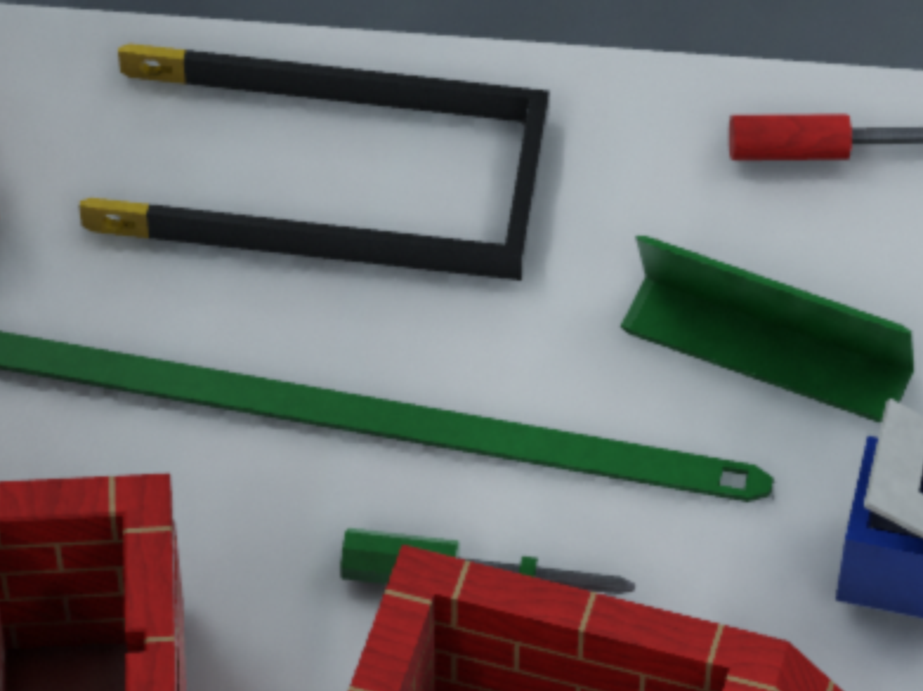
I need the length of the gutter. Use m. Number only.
0.10

